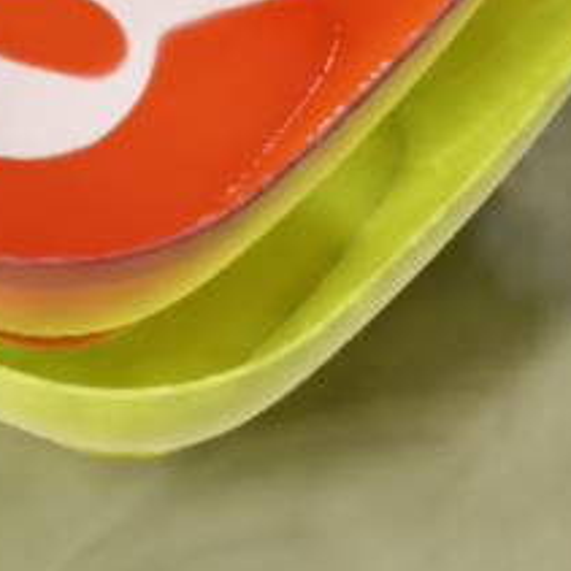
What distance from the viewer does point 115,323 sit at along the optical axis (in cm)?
65.3

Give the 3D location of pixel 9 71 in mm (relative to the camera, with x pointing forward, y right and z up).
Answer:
(744, -54, 42)

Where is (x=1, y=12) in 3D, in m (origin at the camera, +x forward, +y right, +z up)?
(0.754, -0.056, 0.054)

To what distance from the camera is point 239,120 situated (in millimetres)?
736

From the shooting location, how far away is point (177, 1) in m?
0.76

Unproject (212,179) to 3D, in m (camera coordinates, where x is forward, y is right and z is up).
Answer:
(0.727, -0.014, 0.020)

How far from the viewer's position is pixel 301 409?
743 mm

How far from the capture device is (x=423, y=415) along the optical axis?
2.435ft

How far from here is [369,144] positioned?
78.0 centimetres

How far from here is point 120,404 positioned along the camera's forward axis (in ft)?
2.11

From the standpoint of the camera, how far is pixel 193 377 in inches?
29.24

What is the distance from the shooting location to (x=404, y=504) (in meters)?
0.73
